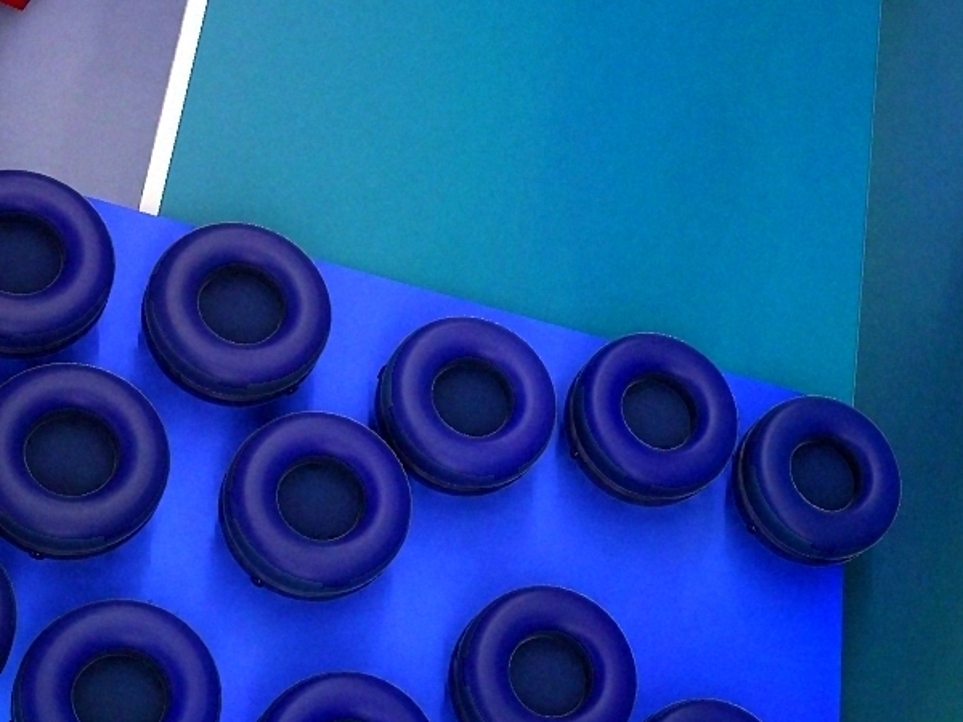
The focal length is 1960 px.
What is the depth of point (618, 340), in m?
0.910
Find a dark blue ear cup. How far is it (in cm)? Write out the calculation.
Position in the image: (76, 482)
Endpoints: (85, 364), (85, 559)
Apparent span = 559 - 364 = 195 px
Actual span ≈ 8.1 cm
Distance from the camera = focal length × actual span / apparent span = 1960 × 8.1 / 195 = 81.4 cm
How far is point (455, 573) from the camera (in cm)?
88.6
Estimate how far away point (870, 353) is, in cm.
102.4
